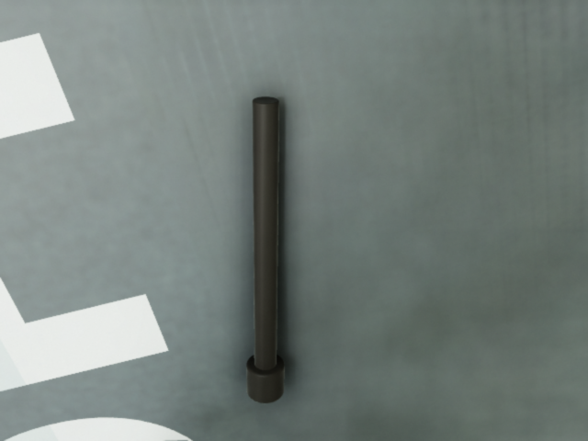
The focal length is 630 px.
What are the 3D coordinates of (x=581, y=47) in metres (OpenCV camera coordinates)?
(0.033, -0.020, 0.072)

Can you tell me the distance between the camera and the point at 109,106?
0.069 m

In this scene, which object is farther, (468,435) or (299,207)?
(468,435)

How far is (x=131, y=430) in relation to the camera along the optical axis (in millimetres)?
92

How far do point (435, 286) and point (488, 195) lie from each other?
0.048 feet

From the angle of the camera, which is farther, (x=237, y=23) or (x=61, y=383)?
(x=61, y=383)

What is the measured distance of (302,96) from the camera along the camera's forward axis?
0.233 ft

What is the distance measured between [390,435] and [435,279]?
2.9 centimetres

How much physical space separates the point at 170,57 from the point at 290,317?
3.8 cm

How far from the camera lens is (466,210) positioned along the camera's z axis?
8.1 cm

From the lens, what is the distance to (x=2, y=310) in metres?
0.080

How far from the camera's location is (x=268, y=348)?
3.26 inches

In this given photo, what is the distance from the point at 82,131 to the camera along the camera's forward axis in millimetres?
70

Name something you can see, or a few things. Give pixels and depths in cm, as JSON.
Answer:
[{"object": "black screw", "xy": [266, 134], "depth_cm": 7.0}]

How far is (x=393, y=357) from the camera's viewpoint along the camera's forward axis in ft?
0.299

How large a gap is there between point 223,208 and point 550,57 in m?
0.042

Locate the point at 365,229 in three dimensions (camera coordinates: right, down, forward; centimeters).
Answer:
(0.9, 0.1, 8.0)
